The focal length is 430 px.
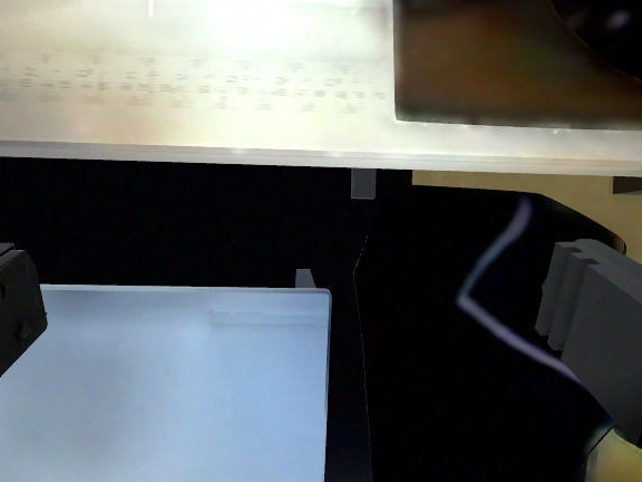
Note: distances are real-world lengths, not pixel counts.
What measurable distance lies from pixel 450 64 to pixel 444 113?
2.5 cm

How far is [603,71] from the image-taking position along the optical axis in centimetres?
22.6

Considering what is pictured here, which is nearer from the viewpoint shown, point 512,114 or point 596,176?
point 512,114

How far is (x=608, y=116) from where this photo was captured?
0.23 m

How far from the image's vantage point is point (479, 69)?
22.3 centimetres

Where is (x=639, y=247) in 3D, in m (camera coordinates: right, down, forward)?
(0.269, 0.005, 0.371)

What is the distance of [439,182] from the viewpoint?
78.1 centimetres

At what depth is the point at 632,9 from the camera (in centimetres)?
20.7

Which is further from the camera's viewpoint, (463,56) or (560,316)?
(463,56)

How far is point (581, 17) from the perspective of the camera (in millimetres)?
217

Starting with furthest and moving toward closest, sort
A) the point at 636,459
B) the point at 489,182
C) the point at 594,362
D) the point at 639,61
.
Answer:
the point at 489,182 > the point at 636,459 > the point at 639,61 > the point at 594,362

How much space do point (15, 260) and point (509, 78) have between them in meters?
0.23

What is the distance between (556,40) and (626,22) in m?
0.03

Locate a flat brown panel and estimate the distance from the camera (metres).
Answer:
(458, 51), 0.222 metres

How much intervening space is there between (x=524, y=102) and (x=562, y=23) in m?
0.04

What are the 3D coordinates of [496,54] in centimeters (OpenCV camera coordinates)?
(9.0, -9.6, 22.3)

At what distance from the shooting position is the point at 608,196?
369mm

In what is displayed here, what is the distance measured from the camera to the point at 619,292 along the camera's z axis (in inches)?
2.14
